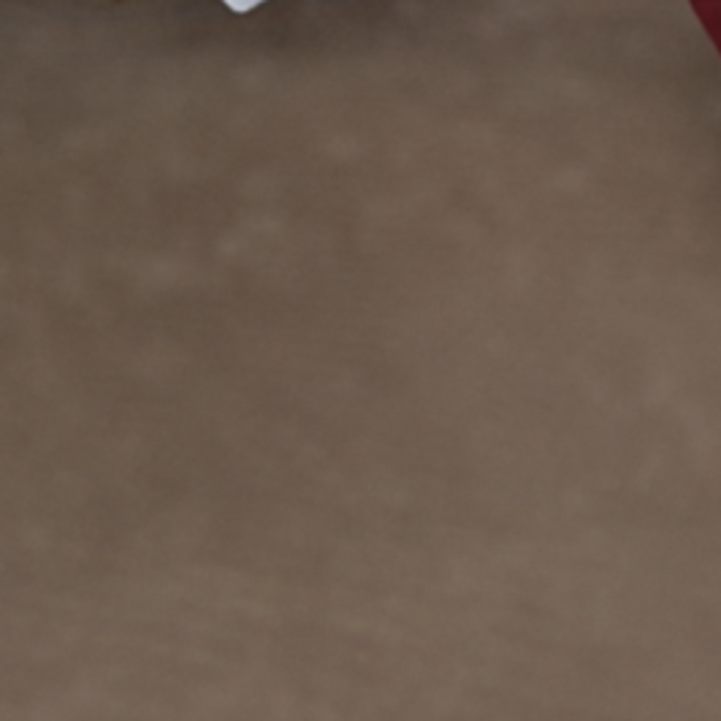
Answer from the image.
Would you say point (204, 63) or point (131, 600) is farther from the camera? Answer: Point (204, 63).
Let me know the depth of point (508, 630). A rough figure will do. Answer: 11 cm.
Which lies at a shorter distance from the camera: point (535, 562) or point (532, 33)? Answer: Point (535, 562).
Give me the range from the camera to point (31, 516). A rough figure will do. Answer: 11 cm.
